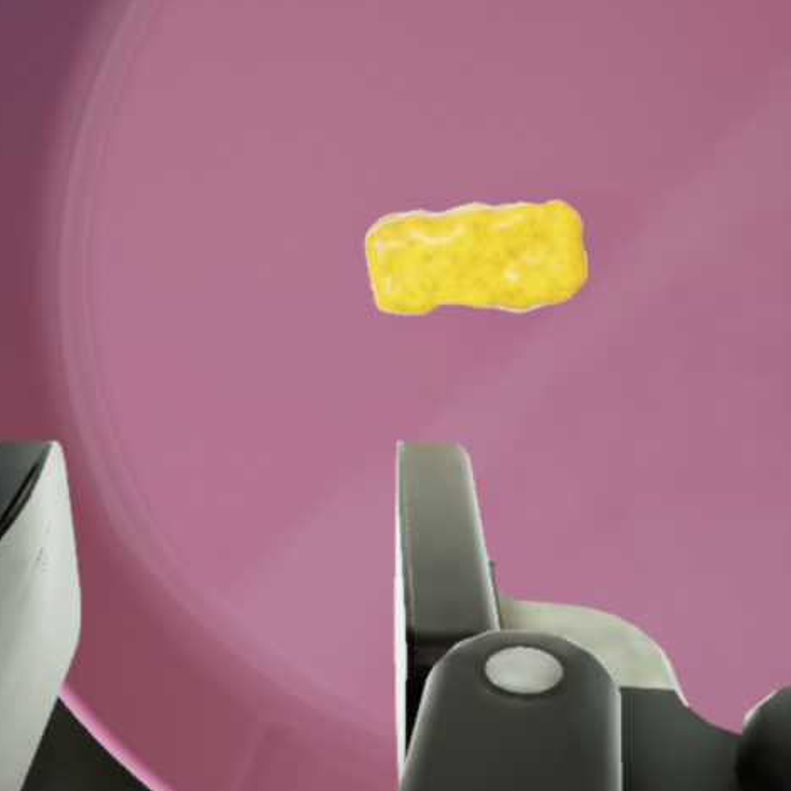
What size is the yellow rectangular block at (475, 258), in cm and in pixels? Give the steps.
Actual size: about 2.8 cm
Opposite edges: (367, 262), (585, 254)
Size in pixels = sqrt((585 - 367)^2 + (262 - 254)^2) = 218 px
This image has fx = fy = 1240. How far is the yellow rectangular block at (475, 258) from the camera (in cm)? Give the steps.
Depth = focal length * actual size / size in pixels = 1240 * 2.8 / 218 = 15.9 cm
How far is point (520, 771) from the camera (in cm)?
6.7
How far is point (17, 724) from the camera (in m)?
0.10
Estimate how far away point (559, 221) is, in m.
0.16
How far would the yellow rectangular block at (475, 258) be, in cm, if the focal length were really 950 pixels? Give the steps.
Depth = focal length * actual size / size in pixels = 950 * 2.8 / 218 = 12.2 cm
